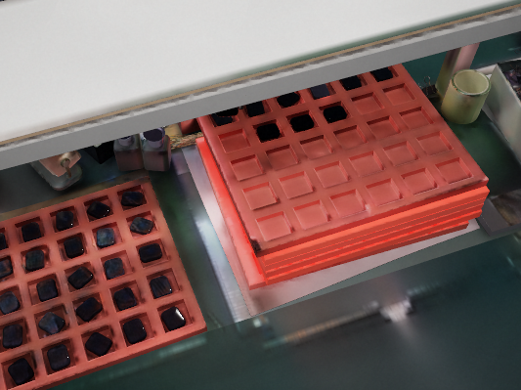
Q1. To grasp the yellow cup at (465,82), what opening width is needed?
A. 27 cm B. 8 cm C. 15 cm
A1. B

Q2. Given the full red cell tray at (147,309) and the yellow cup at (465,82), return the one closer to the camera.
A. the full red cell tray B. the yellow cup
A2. A

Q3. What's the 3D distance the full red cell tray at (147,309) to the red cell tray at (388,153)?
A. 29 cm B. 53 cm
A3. B

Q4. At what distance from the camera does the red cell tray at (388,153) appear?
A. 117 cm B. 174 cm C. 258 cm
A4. A

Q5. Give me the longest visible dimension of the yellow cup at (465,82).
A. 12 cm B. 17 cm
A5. A

